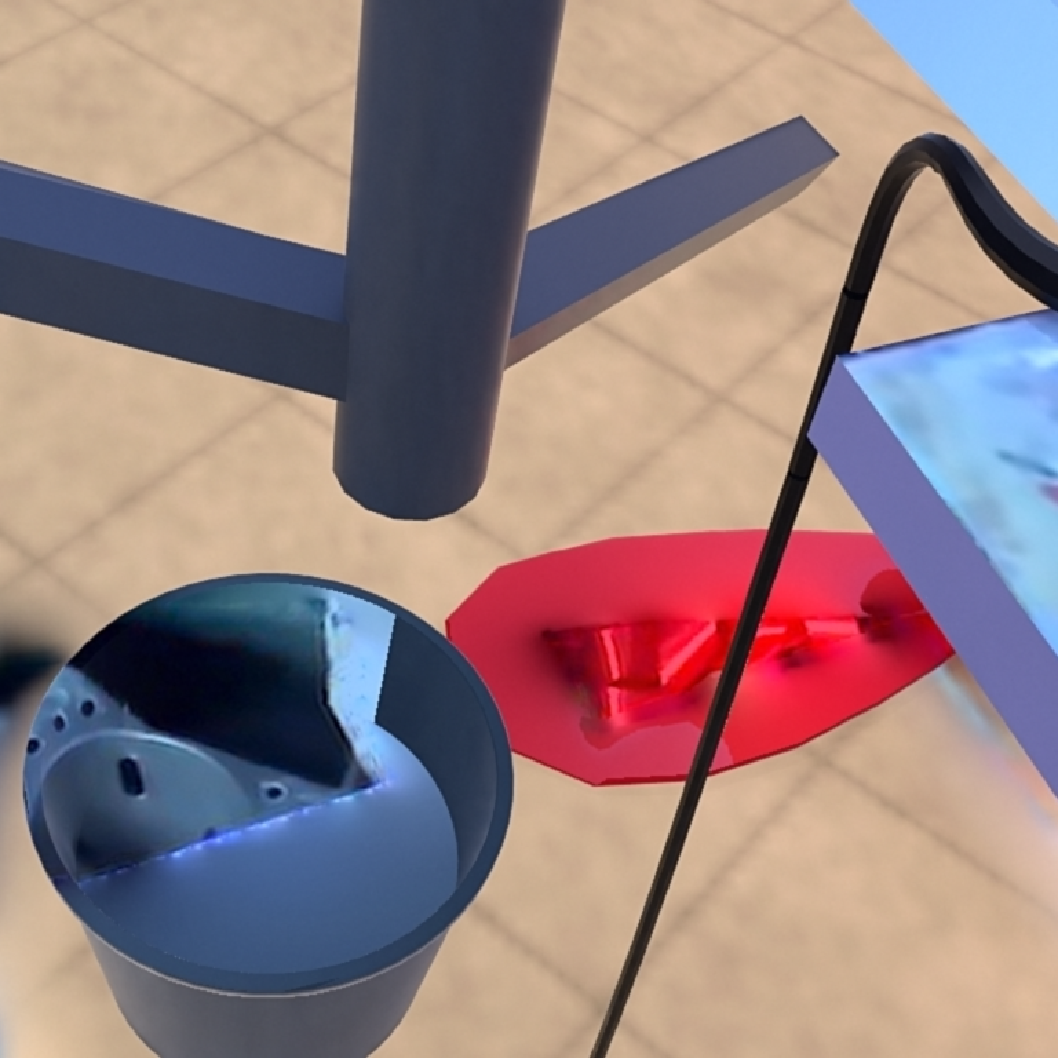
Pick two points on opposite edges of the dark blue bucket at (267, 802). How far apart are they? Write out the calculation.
Real size ≈ 28.9 cm
Opposite edges: (26, 815), (511, 815)
Size in the image = 511 - 26 = 485 px
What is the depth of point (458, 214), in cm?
84.8
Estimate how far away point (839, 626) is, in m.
1.359
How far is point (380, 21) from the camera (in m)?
0.787
